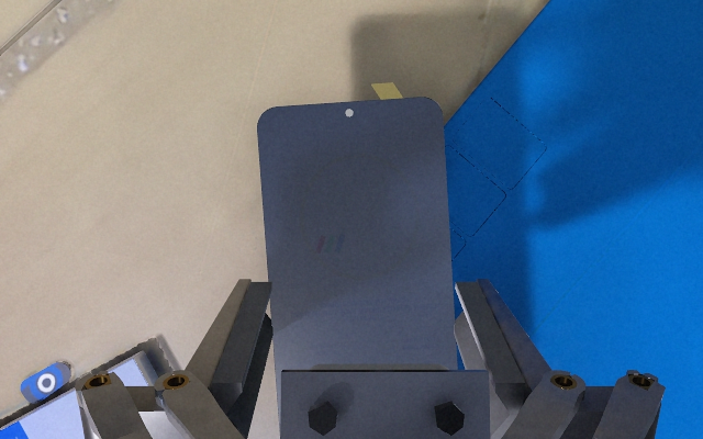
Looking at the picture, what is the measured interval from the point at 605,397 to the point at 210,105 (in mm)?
198

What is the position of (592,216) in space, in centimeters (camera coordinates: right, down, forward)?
(10.9, -0.1, 26.6)

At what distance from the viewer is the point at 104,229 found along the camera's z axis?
264mm

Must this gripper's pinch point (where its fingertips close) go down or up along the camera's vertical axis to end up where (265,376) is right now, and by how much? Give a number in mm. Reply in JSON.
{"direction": "down", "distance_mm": 44}

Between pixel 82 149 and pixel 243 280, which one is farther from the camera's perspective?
pixel 82 149

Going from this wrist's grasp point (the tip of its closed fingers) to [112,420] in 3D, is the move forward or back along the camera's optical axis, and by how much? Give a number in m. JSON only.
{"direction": "back", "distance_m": 0.090}

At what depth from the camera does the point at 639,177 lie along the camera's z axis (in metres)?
0.266

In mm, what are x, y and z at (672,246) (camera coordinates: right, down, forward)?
(147, 12, 268)

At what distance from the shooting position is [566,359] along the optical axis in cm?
26.9

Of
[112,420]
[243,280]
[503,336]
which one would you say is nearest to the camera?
[112,420]

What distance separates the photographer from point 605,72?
0.263 meters

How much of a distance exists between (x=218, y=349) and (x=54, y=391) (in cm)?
14.8

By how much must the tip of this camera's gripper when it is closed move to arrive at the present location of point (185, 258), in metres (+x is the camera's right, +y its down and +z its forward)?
(-0.080, -0.011, 0.049)

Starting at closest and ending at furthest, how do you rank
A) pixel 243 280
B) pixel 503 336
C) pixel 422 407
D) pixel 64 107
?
pixel 422 407
pixel 503 336
pixel 243 280
pixel 64 107

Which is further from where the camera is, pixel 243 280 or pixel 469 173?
pixel 469 173

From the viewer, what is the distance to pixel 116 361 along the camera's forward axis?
10.53 inches

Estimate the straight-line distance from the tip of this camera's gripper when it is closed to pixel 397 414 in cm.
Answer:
14.2

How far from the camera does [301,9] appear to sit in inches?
10.32

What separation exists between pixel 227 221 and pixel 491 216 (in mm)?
119

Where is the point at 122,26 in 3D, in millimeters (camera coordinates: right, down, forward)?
(-102, -86, 260)

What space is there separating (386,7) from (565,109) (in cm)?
9.3

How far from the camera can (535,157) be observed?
0.265 metres

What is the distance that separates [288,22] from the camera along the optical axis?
0.262 m

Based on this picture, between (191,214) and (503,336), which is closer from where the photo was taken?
(503,336)

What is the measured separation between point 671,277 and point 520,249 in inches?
2.80

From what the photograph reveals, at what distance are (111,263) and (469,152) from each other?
0.556 feet

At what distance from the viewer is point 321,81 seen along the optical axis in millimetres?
264
